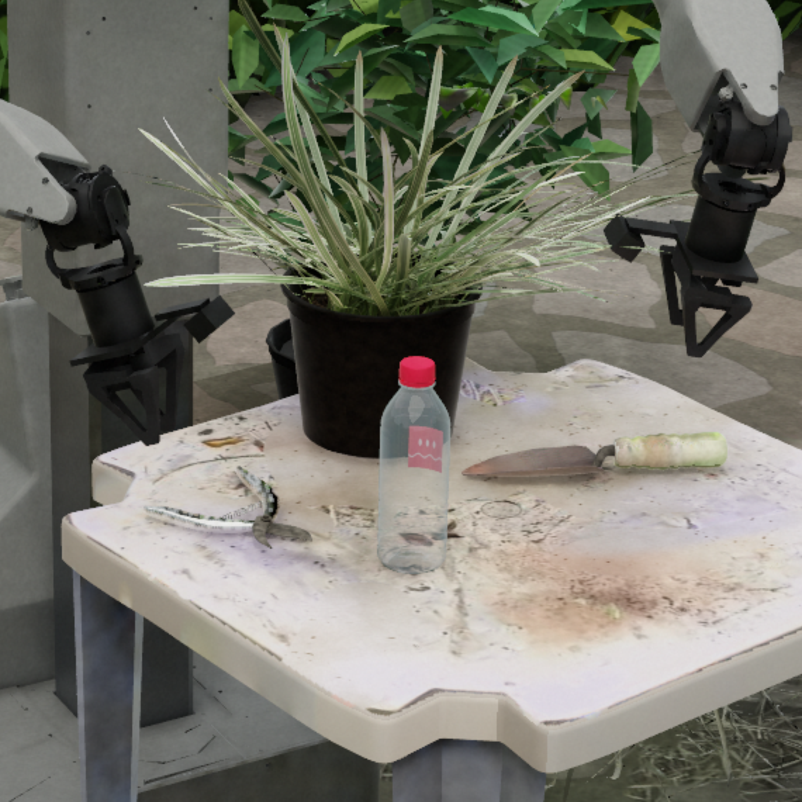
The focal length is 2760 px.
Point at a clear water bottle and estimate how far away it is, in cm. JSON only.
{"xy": [414, 481], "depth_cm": 244.9}
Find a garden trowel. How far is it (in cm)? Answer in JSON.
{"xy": [670, 446], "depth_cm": 270.4}
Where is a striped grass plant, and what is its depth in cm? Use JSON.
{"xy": [396, 311], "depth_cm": 270.3}
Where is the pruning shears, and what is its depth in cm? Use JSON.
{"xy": [183, 519], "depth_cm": 255.5}
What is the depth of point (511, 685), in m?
2.298
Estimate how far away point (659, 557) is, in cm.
253.7
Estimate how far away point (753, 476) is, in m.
2.717
